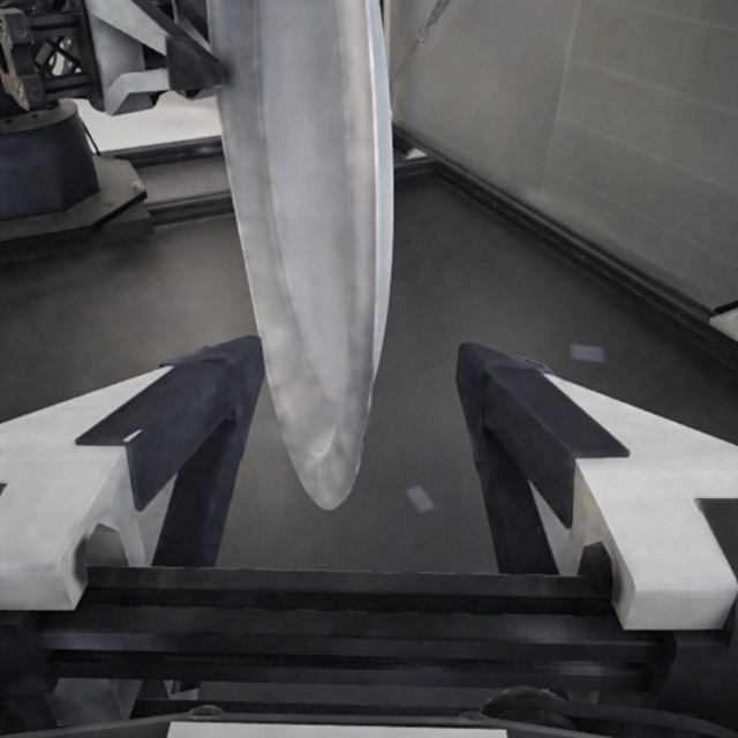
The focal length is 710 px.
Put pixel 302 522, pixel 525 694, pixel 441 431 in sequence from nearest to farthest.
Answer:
pixel 525 694
pixel 302 522
pixel 441 431

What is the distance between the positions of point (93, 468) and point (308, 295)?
21.6cm

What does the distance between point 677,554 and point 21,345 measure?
0.528 m

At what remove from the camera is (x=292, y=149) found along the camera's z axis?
0.289 metres

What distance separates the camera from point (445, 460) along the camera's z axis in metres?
0.420

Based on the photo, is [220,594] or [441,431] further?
[441,431]

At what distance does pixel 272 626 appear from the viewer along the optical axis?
8.1cm

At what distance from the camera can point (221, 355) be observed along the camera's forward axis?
0.462ft

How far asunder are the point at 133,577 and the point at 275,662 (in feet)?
0.067

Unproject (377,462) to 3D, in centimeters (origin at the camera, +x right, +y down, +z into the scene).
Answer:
(0.5, 5.6, 41.8)

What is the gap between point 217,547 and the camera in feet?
0.435

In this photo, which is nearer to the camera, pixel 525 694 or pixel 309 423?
pixel 525 694

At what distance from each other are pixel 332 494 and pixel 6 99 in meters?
0.547

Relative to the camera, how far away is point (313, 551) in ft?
1.196

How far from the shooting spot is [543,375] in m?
0.131

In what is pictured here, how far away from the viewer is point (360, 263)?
0.497 feet

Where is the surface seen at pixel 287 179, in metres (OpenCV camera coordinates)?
(-0.035, -0.083, 0.308)
